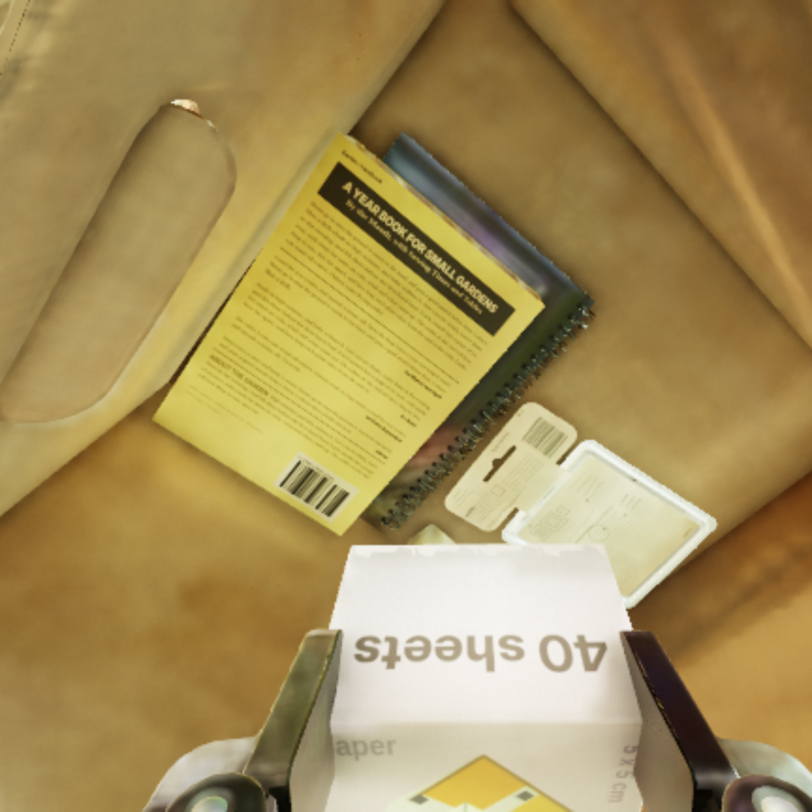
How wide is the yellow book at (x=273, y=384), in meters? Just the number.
0.138

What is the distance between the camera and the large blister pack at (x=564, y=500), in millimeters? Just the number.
383

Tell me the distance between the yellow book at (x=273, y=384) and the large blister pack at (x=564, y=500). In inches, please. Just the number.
8.1

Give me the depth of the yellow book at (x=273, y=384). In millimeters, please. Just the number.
326

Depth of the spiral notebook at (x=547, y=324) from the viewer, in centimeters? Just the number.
34.4

